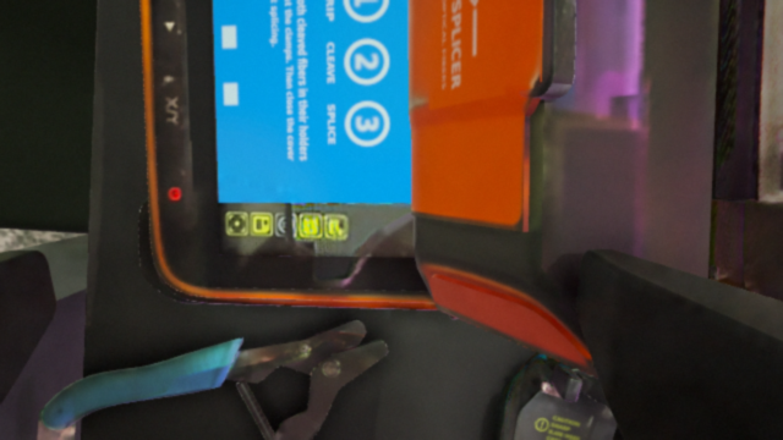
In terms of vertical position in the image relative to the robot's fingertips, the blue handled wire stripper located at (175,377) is further down.
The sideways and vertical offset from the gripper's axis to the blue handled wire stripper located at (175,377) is 3.1 in left and 4.0 in down.
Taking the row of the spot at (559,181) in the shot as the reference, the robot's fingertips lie below it.
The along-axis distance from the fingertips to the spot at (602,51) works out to 0.4 in.
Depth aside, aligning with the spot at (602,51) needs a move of 1.7 in right and 1.3 in up.
